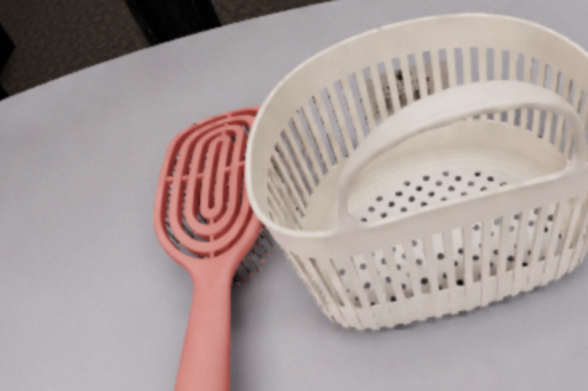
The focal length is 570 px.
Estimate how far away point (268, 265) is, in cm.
32.5
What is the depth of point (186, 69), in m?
0.44
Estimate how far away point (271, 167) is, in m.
0.25
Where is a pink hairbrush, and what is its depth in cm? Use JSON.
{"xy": [204, 386], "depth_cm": 25.5}
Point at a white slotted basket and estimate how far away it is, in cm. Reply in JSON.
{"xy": [423, 109], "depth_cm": 15.1}
